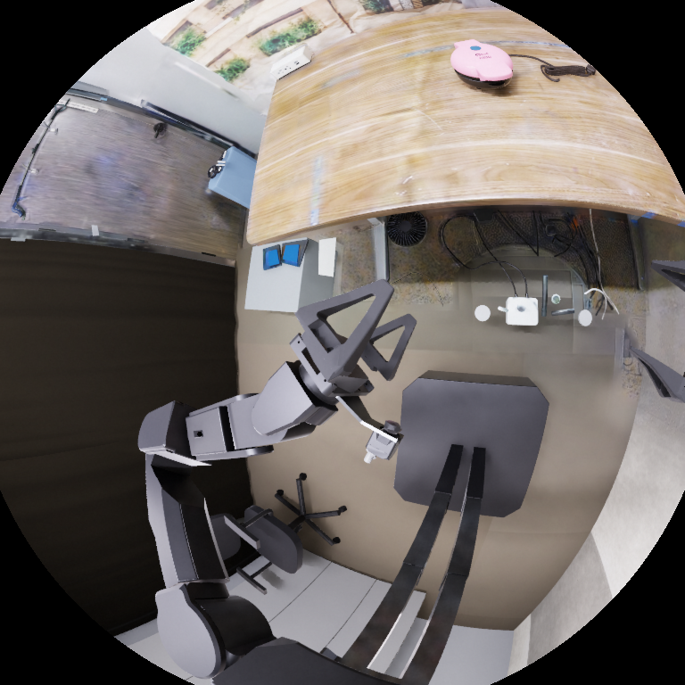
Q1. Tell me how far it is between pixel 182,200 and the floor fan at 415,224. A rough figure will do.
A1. about 164 cm

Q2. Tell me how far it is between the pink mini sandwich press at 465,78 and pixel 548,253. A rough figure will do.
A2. about 96 cm

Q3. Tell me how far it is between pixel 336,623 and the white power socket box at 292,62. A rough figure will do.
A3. about 274 cm

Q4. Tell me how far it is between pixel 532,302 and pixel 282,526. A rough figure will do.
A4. about 161 cm

